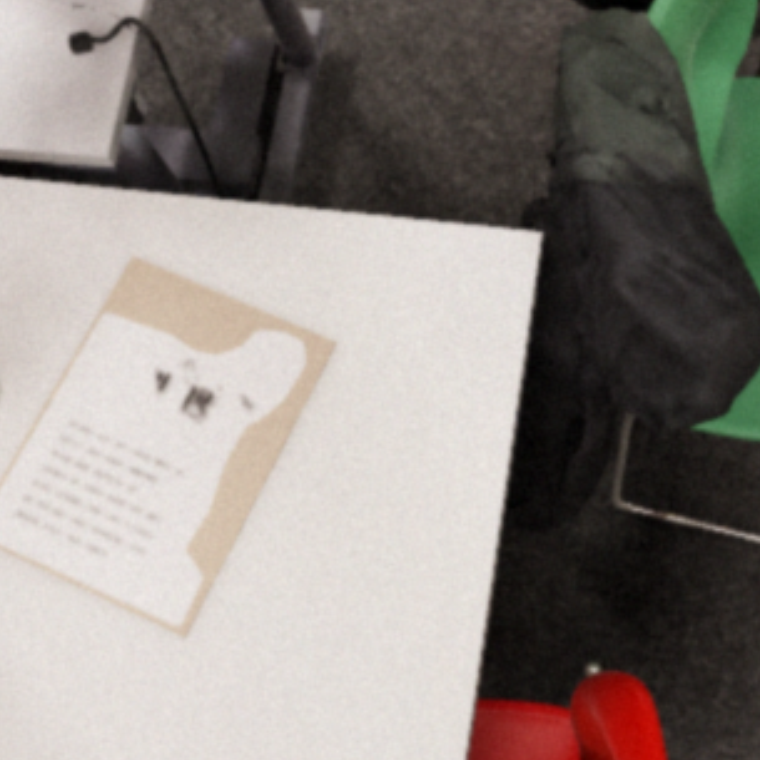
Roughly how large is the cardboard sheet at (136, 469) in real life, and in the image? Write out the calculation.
Real size ~ 28.8 cm
Opposite edges: (77, 585), (226, 295)
Size in pixels = sqrt((226 - 77)**2 + (585 - 295)**2) = 326 px
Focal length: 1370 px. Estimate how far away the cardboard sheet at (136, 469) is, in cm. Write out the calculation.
Depth = focal length * real size / size in pixels = 1370 * 28.8 / 326 = 121.0 cm
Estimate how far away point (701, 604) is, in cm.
187.3
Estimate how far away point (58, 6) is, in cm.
136.6
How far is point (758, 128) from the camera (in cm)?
167.0
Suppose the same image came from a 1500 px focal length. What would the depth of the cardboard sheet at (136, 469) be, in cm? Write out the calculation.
Depth = focal length * real size / size in pixels = 1500 * 28.8 / 326 = 132.5 cm
